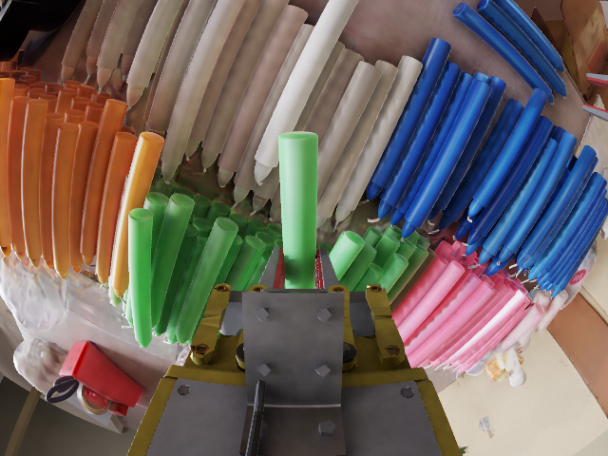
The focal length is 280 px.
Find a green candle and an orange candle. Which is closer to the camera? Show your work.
Green candle: at (294, 165), depth ≈ 15.0 cm
Orange candle: at (95, 192), depth ≈ 22.5 cm
Comparison: 15.0 < 22.5
Closer to the camera: green candle
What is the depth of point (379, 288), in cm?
13.8
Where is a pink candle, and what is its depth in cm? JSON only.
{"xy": [481, 315], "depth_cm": 36.4}
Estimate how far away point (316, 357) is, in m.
0.069
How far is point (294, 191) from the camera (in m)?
0.158
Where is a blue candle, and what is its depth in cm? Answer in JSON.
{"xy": [419, 101], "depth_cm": 24.4}
